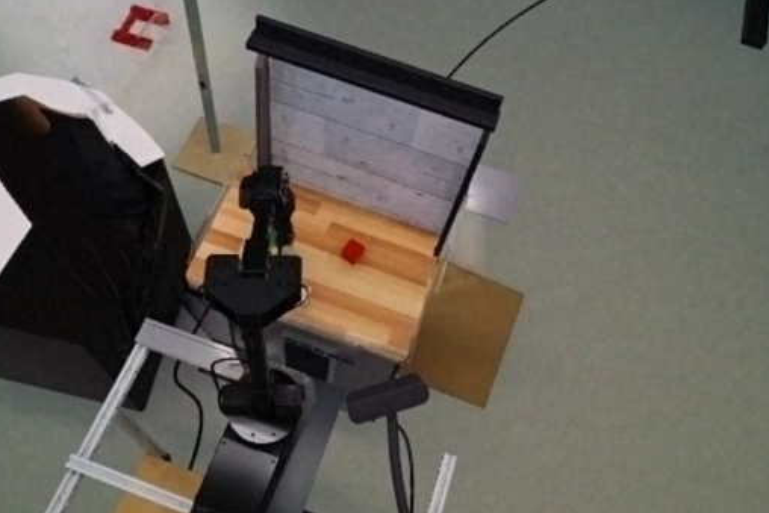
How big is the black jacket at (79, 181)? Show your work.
Physical size ≈ 45.5 cm
Endpoints: (19, 95), (151, 286)
Size in pixels = √((151 − 19)² + (286 − 95)²) = 232 px
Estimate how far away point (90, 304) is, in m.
1.18
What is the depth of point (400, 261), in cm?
121.7
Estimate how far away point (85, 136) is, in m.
1.29
